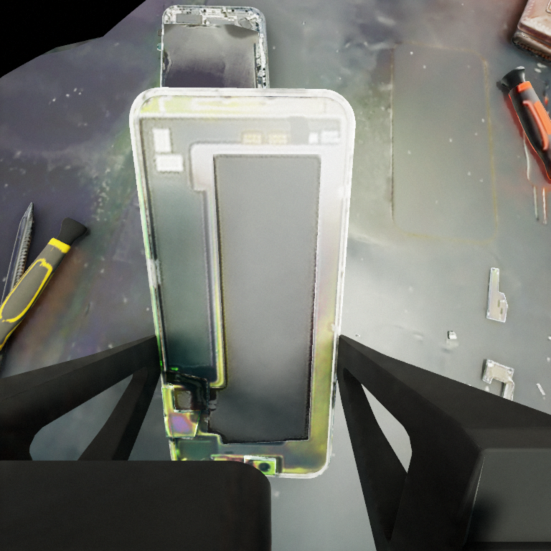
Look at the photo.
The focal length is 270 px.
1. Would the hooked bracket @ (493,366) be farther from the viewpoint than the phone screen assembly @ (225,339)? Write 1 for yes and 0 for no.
1
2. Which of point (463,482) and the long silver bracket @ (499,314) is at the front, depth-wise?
point (463,482)
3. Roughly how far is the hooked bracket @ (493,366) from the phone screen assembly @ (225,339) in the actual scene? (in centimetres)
18.5
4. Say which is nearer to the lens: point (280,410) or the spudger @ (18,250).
point (280,410)
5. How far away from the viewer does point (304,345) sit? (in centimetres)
11.3
